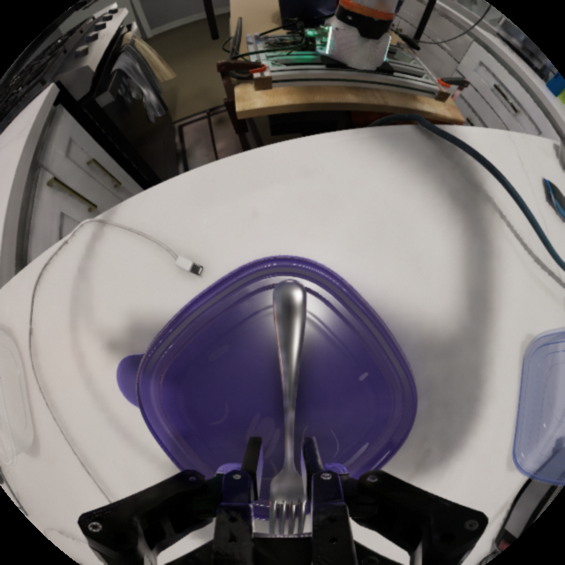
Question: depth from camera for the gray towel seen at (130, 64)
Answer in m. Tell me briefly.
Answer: Maybe 0.404 m.

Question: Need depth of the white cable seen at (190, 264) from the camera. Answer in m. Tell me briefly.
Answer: Approximately 0.144 m.

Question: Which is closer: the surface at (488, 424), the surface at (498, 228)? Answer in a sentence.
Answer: It's the surface at (488, 424).

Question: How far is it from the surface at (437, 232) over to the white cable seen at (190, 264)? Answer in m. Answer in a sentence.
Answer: My estimate is 0.179 m.

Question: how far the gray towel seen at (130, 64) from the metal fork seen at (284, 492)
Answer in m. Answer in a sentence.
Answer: My estimate is 0.973 m.

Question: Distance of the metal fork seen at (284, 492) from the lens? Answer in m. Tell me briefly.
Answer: 0.119 m.

